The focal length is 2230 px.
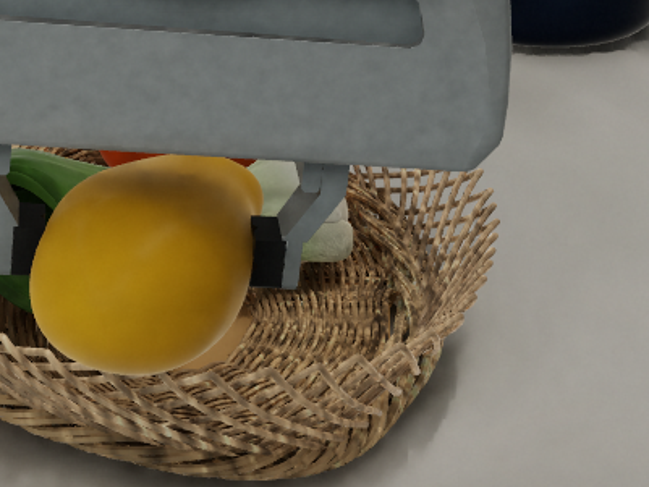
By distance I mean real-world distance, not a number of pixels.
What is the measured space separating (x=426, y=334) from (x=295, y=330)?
4.30 inches

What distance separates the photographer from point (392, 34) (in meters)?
0.64

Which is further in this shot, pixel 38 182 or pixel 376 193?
pixel 376 193

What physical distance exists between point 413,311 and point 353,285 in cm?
4.5

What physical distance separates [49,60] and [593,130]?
0.56 m

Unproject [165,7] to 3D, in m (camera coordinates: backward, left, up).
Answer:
(-0.628, 0.045, 0.067)

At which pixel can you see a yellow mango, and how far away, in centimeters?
[159,238], 63.3 centimeters

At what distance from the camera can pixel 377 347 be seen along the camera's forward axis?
890 millimetres

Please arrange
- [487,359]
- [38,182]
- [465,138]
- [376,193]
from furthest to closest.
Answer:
[376,193], [487,359], [38,182], [465,138]

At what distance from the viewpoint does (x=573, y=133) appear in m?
1.14

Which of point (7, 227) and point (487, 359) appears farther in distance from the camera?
point (487, 359)

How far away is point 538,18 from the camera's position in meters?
1.23

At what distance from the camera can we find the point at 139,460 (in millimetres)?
791

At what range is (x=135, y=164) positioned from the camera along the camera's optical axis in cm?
69.1

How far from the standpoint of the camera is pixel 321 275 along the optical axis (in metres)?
0.94

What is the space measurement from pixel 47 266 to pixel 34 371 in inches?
5.42

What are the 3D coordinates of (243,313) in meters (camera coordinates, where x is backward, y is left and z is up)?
(-0.919, 0.033, -0.029)

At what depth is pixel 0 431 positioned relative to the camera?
0.82 metres
